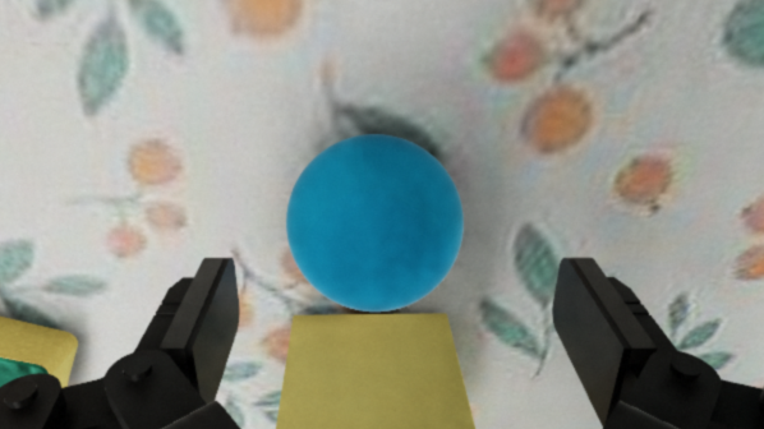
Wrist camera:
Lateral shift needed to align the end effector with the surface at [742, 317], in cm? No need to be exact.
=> 17 cm right
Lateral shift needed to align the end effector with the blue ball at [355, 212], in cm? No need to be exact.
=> 1 cm left
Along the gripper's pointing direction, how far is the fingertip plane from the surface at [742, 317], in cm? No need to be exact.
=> 8 cm
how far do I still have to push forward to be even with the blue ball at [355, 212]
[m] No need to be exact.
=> 0.02 m
